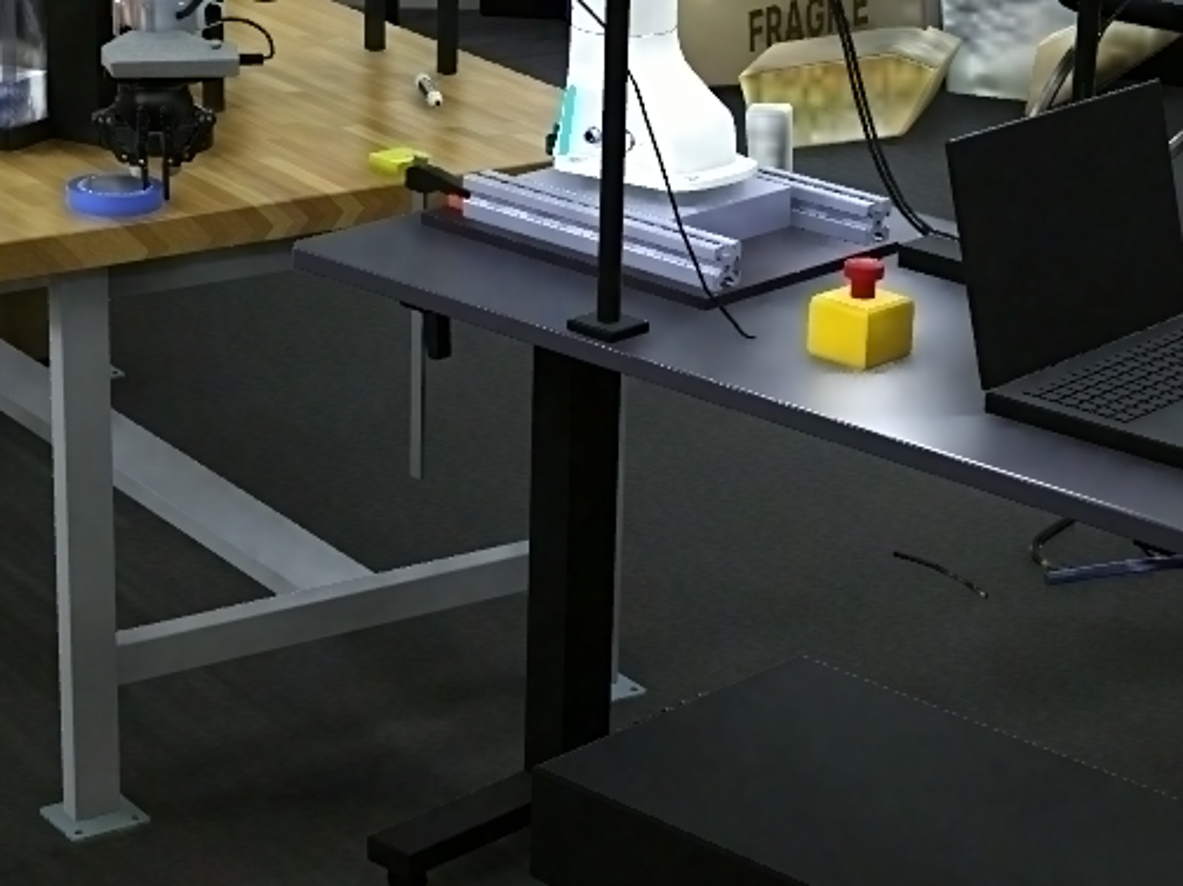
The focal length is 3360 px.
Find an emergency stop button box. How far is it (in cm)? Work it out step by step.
Position in the image: (864, 344)
Endpoints: (858, 368), (865, 258)
Size in pixels = √((865 − 858)² + (368 − 258)²) = 110 px
Physical size ≈ 10.3 cm
Depth = focal length × physical size / size in pixels = 3360 × 10.3 / 110 = 314.6 cm
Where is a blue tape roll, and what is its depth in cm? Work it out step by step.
Position in the image: (116, 186)
Endpoints: (68, 193), (161, 193)
Size in pixels = 161 − 68 = 93 px
Physical size ≈ 9.9 cm
Depth = focal length × physical size / size in pixels = 3360 × 9.9 / 93 = 357.7 cm
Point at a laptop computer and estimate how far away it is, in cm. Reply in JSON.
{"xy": [1071, 290], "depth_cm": 314.0}
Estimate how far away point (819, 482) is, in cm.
493.2
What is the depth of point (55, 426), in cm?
365.5
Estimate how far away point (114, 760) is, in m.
3.81
